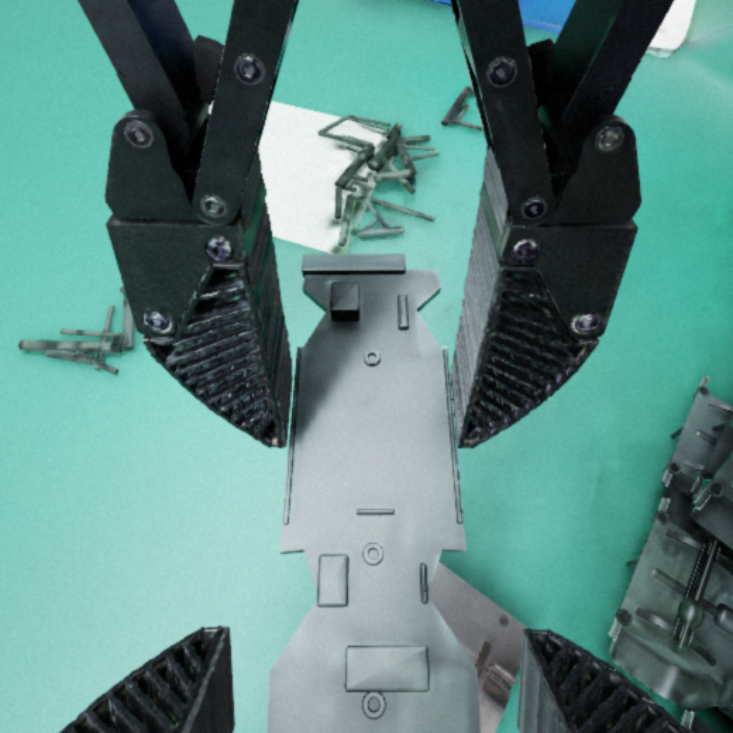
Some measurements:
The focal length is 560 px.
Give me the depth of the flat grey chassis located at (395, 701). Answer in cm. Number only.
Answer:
13.1
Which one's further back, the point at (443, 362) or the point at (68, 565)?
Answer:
point at (68, 565)
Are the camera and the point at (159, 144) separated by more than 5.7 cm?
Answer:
yes
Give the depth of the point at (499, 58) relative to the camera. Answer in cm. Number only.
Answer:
7.8
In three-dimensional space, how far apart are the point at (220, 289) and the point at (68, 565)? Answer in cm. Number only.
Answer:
24.5
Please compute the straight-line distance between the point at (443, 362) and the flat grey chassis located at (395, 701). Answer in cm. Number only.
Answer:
8.4
